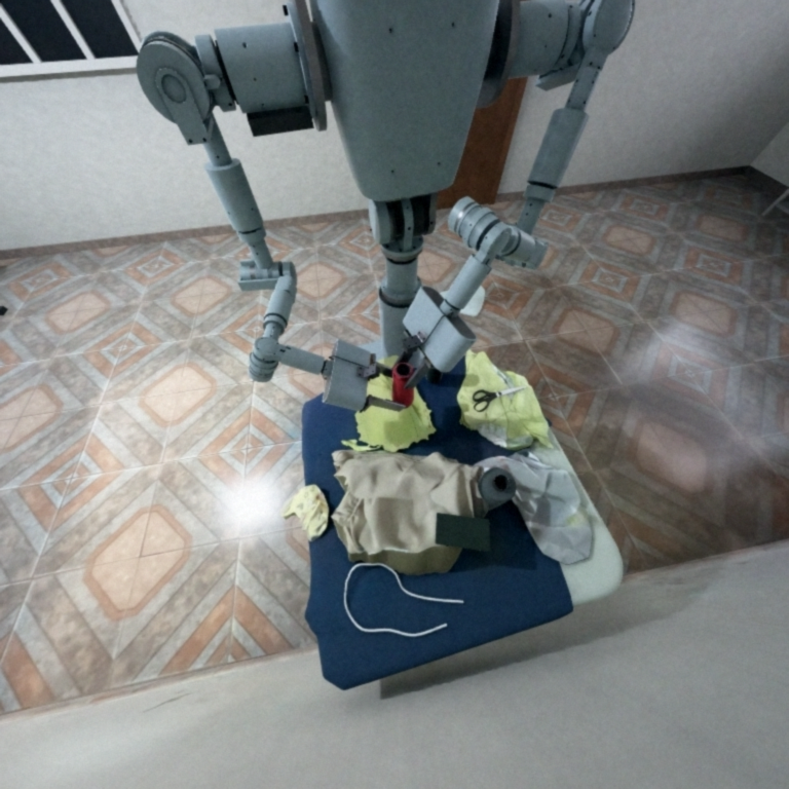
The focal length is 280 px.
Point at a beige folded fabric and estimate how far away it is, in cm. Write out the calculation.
Pixel: (388, 523)
Endpoints: (333, 511), (485, 514)
Size in pixels = sqrt((485 - 333)^2 + (514 - 511)^2) = 152 px
True size ≈ 34.8 cm
Distance = focal length * true size / size in pixels = 280 * 34.8 / 152 = 64.1 cm
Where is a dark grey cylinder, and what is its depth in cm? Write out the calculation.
Pixel: (489, 486)
Endpoints: (480, 494), (513, 478)
Size in pixels = sqrt((513 - 480)^2 + (494 - 478)^2) = 37 px
True size ≈ 7.9 cm
Distance = focal length * true size / size in pixels = 280 * 7.9 / 37 = 59.8 cm
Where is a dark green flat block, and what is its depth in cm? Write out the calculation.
Pixel: (454, 535)
Endpoints: (435, 528), (489, 535)
Size in pixels = sqrt((489 - 435)^2 + (535 - 528)^2) = 54 px
True size ≈ 11.5 cm
Distance = focal length * true size / size in pixels = 280 * 11.5 / 54 = 59.6 cm
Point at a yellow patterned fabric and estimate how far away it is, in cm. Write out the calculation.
Pixel: (308, 499)
Endpoints: (292, 495), (326, 525)
Size in pixels = sqrt((326 - 292)^2 + (525 - 495)^2) = 45 px
True size ≈ 12.0 cm
Distance = focal length * true size / size in pixels = 280 * 12.0 / 45 = 74.7 cm
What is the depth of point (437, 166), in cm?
59.9
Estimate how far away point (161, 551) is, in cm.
134.8
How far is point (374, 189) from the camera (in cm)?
60.6
